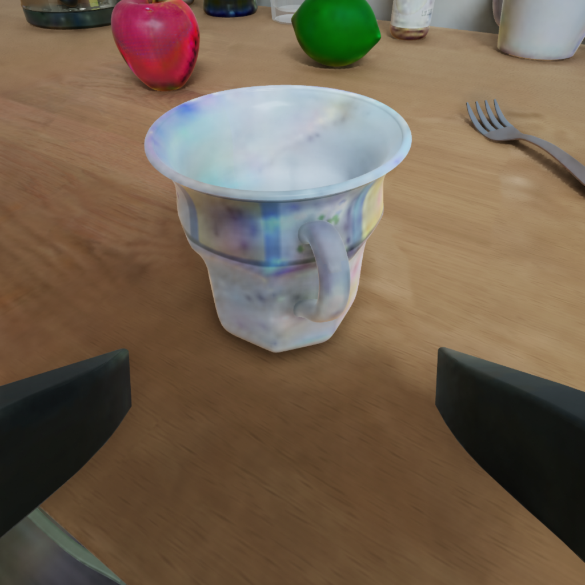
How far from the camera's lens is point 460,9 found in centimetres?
55.1

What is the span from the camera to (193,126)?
0.503 feet

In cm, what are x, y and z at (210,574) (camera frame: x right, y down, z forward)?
(-2.3, 7.7, 11.7)

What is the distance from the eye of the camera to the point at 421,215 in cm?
24.4

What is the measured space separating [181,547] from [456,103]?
0.386 metres

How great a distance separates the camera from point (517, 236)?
22.9cm

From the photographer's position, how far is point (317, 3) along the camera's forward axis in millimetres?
401

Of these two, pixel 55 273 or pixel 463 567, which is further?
pixel 55 273

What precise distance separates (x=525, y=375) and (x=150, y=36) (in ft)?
1.251

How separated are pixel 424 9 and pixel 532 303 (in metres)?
0.459

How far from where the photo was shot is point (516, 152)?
0.301 m

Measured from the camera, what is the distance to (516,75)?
42.5cm

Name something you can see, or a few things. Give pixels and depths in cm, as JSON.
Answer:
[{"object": "green lime", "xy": [337, 40], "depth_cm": 40.7}, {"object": "red apple", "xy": [161, 65], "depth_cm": 36.5}, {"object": "white patterned cup", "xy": [284, 181], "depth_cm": 18.4}, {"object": "silver fork", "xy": [500, 133], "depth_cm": 31.9}]

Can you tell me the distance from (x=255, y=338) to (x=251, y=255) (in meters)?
0.048

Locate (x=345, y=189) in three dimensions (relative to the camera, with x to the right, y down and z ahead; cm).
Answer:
(1.4, -2.7, 10.9)

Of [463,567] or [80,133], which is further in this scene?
[80,133]

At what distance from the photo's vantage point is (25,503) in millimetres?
75

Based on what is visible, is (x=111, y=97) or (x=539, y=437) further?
(x=111, y=97)
